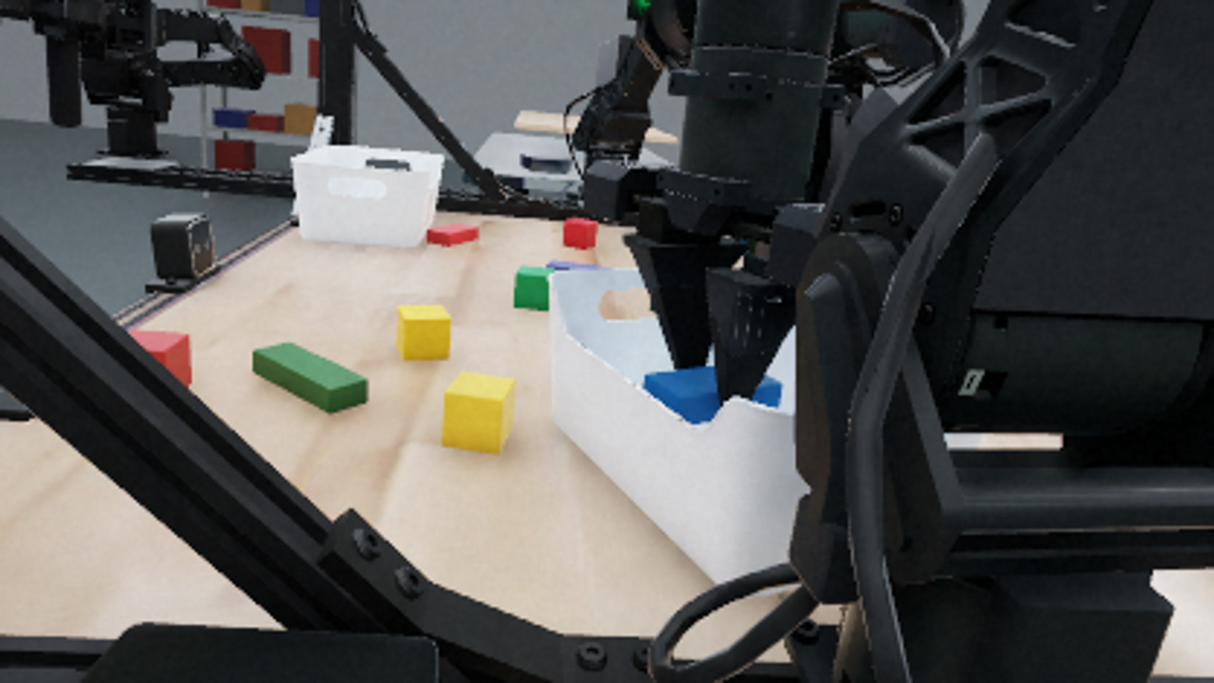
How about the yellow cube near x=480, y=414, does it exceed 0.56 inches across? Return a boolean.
true
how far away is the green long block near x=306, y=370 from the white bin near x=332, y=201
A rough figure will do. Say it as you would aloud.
fifteen inches
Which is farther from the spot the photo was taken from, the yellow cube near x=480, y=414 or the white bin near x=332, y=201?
the white bin
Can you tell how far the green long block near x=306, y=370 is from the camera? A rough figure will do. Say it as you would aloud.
sixteen inches
